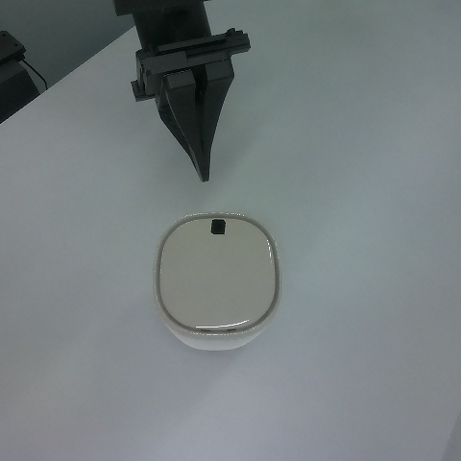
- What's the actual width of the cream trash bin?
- Probably around 12.9 centimeters.
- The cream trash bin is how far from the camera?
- About 34.8 centimeters from the camera.
